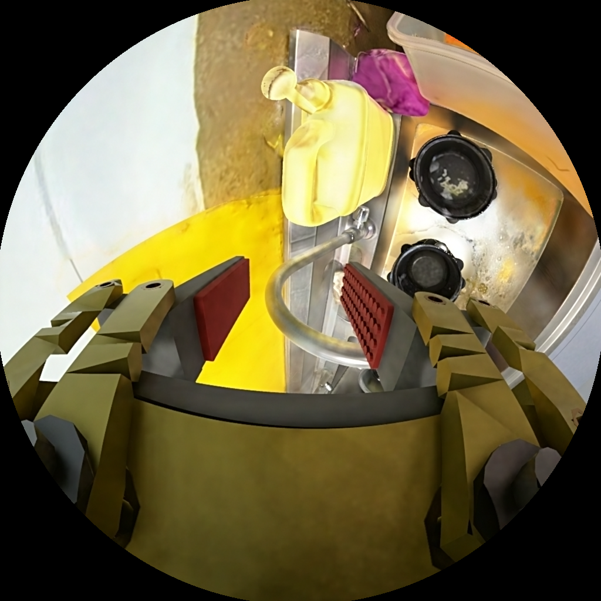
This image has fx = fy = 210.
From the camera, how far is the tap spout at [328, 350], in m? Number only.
0.133
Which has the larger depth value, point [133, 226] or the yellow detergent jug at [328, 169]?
yellow detergent jug at [328, 169]
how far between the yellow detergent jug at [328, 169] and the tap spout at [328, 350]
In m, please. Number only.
0.158
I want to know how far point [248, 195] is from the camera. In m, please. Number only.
0.230
